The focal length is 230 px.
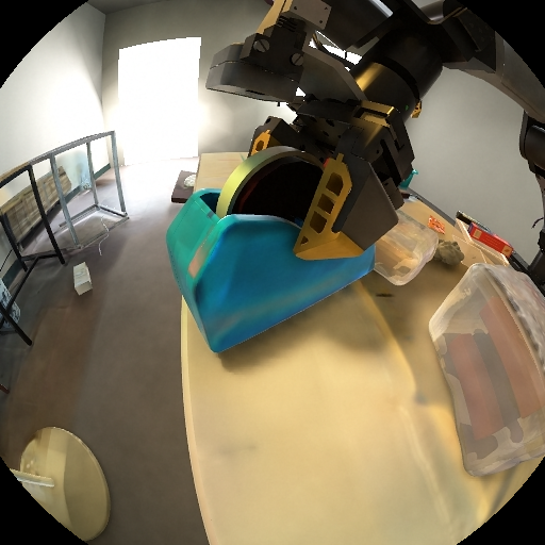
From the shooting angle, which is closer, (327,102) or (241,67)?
(241,67)

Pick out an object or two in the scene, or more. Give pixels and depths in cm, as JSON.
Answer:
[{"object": "blue tape dispenser", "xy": [212, 260], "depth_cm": 10.8}, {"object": "red toothpaste box", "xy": [491, 241], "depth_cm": 27.1}]

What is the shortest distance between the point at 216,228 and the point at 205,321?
5.4 cm

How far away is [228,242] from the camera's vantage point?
10.9cm

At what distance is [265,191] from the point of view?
11.8cm

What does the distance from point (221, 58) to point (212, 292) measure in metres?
0.123

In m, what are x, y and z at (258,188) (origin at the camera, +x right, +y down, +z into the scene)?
(-0.008, -0.044, 0.114)

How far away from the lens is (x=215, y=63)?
80 millimetres

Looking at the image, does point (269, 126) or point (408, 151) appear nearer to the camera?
point (408, 151)

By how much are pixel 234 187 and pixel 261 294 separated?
66mm

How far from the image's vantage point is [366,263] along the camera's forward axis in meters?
0.216

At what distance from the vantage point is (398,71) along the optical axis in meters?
0.095

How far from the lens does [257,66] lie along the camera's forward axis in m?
0.073

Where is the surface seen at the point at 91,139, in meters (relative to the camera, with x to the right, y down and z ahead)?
(-1.305, -0.953, 1.056)

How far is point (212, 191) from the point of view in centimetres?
13.4

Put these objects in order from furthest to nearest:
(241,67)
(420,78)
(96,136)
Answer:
(96,136) > (420,78) > (241,67)

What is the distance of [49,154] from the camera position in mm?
803
